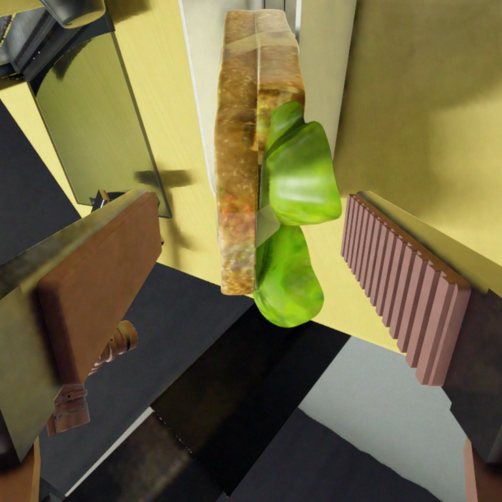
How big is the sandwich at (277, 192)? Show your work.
Physical size ≈ 15.1 cm
Opposite edges: (275, 9), (280, 326)
Size in the image = √((280 − 275)² + (326 − 9)²) = 317 px
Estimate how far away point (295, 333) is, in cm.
56.8
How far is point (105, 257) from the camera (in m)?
0.065
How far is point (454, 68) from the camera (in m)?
0.150
